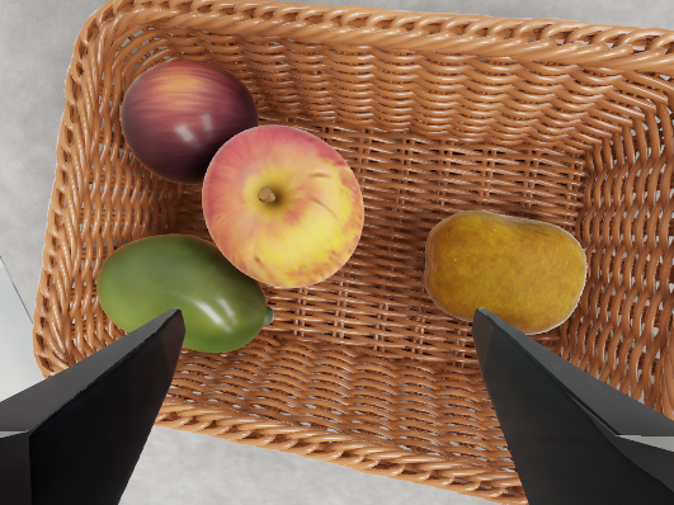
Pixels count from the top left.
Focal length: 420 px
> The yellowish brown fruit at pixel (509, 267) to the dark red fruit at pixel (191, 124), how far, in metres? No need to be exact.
0.15
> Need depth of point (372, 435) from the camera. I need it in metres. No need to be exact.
0.19
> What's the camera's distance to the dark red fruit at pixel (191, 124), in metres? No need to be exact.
0.19
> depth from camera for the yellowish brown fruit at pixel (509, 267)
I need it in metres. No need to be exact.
0.17
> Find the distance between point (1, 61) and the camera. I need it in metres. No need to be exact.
0.28
